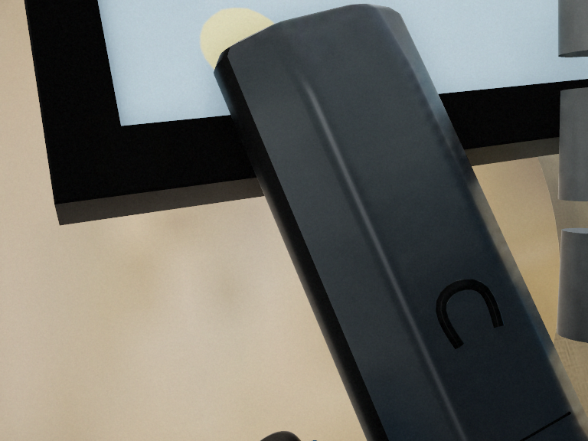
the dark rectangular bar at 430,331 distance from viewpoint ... 4.7 in
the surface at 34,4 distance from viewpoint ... 5.4 in
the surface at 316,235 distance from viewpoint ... 5.0 in
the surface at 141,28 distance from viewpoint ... 5.7 in
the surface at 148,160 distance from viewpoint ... 5.2 in
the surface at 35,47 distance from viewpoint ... 5.3 in
